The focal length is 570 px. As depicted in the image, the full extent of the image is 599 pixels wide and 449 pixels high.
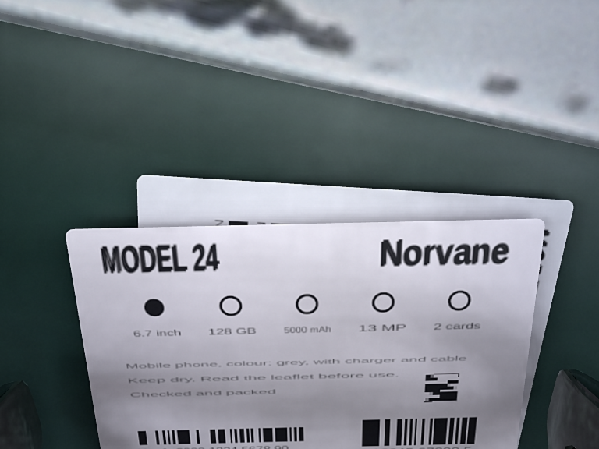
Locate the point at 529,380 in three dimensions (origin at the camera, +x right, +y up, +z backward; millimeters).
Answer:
(43, -29, -106)

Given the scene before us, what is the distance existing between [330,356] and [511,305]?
3.2 cm

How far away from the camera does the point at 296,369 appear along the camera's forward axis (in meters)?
0.102

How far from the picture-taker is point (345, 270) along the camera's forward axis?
96mm

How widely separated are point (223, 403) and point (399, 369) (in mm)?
32

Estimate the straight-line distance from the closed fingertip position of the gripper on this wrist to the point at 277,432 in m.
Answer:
0.010

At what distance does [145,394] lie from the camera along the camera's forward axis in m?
0.104

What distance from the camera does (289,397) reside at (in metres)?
0.104

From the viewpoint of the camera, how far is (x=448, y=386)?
10.4cm

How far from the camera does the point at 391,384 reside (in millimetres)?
103

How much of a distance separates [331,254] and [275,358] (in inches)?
0.87

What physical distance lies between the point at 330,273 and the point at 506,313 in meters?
0.031

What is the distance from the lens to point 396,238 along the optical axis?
9.4 cm

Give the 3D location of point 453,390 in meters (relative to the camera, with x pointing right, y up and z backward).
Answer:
(0.028, -0.030, -0.104)

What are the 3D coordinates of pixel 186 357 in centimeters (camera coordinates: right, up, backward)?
(-2.0, -2.3, -10.1)

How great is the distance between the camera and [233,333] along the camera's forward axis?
10.0cm

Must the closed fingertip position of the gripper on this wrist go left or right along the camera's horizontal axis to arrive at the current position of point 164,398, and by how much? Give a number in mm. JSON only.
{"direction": "left", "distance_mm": 23}

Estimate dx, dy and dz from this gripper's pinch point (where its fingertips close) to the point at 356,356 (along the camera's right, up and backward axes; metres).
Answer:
(0.012, 0.008, -0.002)

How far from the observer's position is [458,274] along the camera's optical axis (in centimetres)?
9.6
